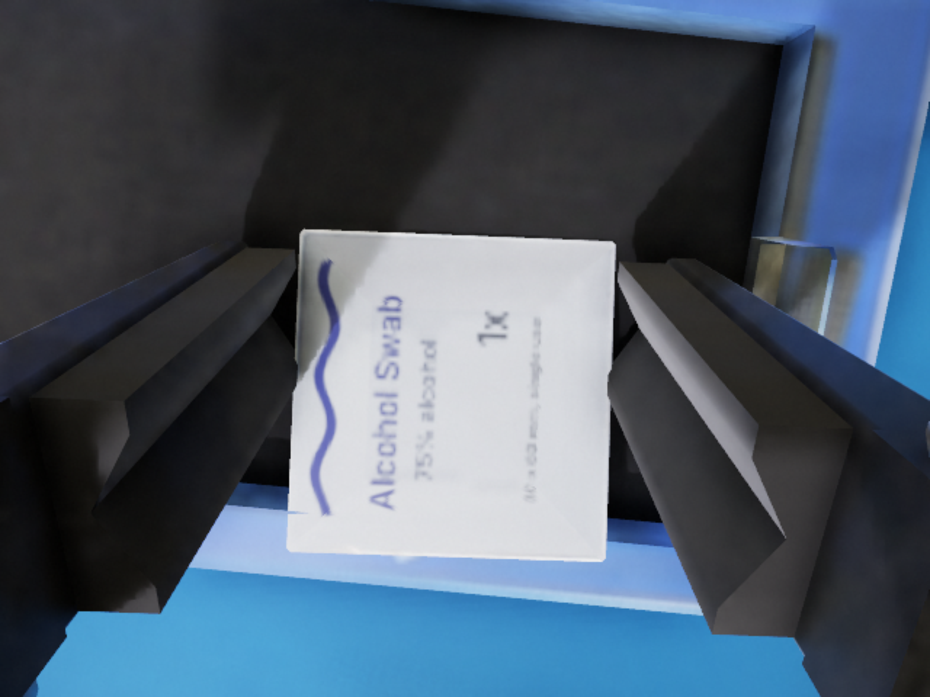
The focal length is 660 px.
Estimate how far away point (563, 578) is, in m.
0.107
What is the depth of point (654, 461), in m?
0.081
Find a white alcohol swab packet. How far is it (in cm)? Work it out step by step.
Location: (503, 385)
Edge pixels: (446, 557), (458, 235)
Size in the image = √((458 − 446)² + (557 − 235)²) = 322 px
True size ≈ 5.2 cm
Depth = focal length × true size / size in the image = 660 × 5.2 / 322 = 10.7 cm
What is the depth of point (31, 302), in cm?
11.0
